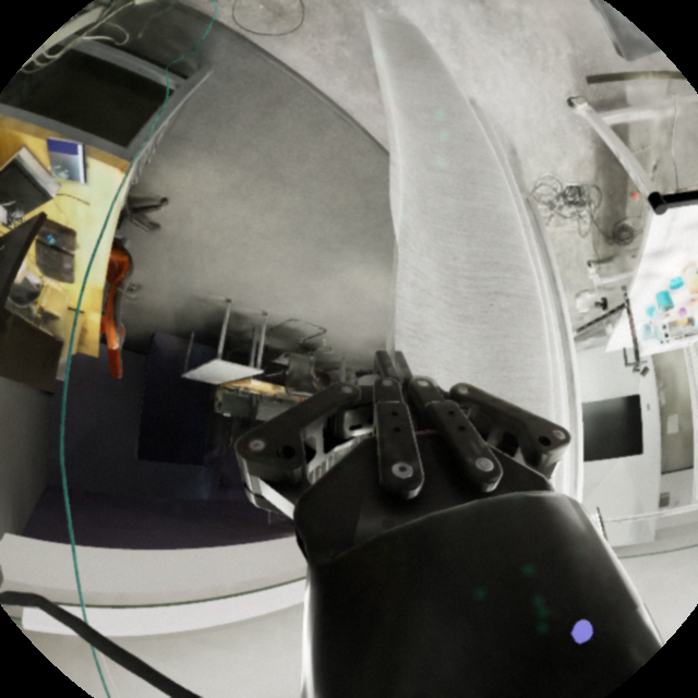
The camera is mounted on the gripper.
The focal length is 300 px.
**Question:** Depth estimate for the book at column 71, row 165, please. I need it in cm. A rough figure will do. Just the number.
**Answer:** 47

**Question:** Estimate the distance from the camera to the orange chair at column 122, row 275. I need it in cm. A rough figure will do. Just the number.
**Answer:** 132

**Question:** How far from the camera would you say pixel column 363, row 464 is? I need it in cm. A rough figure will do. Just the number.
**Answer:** 9

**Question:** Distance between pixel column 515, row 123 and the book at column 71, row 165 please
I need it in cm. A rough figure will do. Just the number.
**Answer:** 183

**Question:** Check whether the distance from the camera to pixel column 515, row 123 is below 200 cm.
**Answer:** yes

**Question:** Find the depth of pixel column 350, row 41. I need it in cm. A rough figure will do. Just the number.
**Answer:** 75

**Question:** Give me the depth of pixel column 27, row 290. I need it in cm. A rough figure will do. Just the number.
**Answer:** 86

